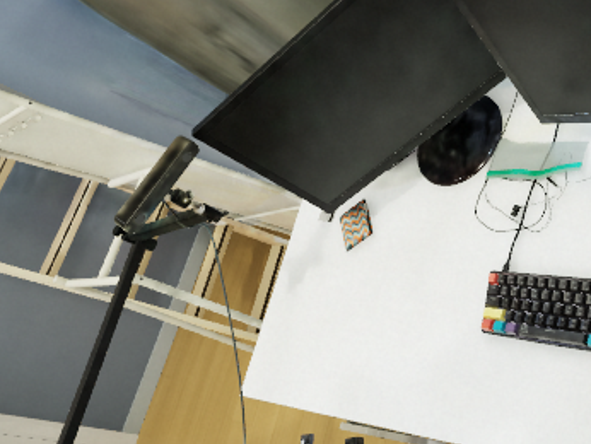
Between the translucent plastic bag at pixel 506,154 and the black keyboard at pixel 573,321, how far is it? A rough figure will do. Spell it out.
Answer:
Thirty-seven centimetres
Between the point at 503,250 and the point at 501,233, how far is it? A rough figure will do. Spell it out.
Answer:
Three centimetres
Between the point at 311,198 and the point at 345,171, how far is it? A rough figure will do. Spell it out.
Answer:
Nine centimetres
